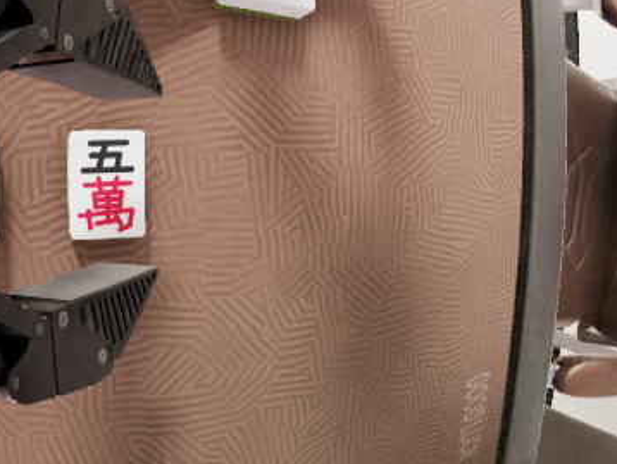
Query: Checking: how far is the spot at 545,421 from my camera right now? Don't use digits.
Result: Forty-five inches.
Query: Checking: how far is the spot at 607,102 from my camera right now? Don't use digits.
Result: Thirty-five inches.
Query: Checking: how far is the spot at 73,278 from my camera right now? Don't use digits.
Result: Seven inches.
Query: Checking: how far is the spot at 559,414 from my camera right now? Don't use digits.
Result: Forty-five inches.
